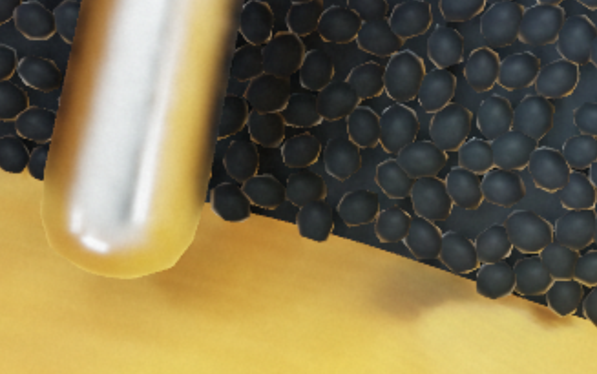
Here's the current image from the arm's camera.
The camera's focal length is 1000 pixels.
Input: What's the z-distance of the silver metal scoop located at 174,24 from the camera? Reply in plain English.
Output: 14 cm.
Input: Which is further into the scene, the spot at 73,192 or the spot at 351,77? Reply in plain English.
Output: The farther one is the spot at 351,77.
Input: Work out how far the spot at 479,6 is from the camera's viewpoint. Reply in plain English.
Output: Roughly 19 cm from the viewpoint.
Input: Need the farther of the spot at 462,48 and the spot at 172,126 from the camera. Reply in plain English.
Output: The spot at 462,48 is farther.
